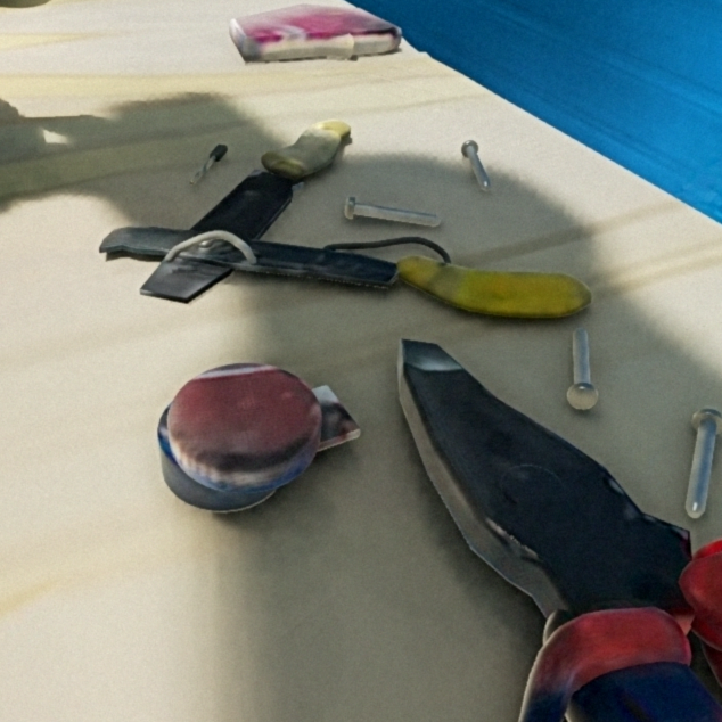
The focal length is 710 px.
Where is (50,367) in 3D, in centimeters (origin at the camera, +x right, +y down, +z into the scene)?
(-7.4, 0.1, 17.0)

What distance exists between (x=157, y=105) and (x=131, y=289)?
0.134m

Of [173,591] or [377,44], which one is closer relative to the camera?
[173,591]

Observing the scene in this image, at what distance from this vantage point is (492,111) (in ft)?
1.069

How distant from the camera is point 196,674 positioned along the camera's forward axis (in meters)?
0.117

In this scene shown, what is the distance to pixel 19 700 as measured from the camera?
0.111 metres

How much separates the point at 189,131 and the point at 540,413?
0.605 feet

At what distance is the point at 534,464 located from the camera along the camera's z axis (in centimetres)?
13.7

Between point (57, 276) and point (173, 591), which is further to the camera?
point (57, 276)

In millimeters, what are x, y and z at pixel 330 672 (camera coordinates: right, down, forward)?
(-5, 52, 120)

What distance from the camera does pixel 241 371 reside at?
14.6cm

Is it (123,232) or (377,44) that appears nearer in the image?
(123,232)

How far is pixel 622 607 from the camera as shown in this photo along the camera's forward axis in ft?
0.367

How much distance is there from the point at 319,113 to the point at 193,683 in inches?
9.73

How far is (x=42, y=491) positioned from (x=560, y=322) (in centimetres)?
14.0

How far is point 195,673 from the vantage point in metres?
0.117

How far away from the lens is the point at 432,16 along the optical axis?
1159 mm
